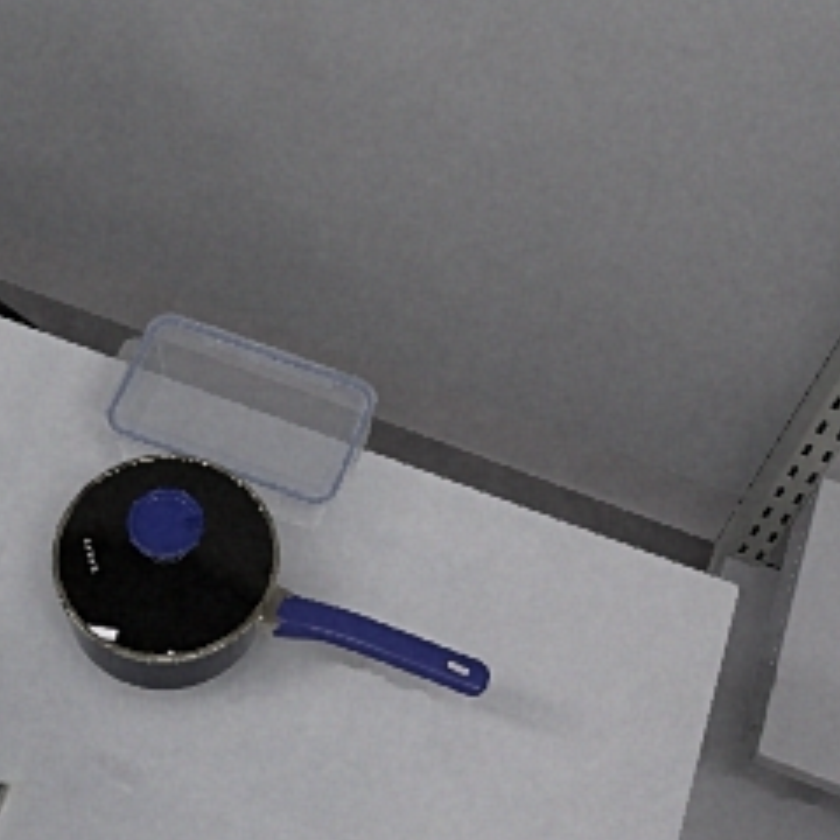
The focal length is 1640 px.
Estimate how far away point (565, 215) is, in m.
1.754
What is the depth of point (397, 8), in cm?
160.2
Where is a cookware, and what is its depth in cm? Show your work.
Pixel: (127, 530)
Edges: (52, 558), (280, 558)
Span in the image = 280 - 52 = 228 px
Real span: about 16.2 cm
Distance from the camera = focal length * real span / span in the image = 1640 * 16.2 / 228 = 116.5 cm
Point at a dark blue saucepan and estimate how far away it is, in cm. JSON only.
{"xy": [432, 666], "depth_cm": 113.8}
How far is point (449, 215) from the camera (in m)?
1.825
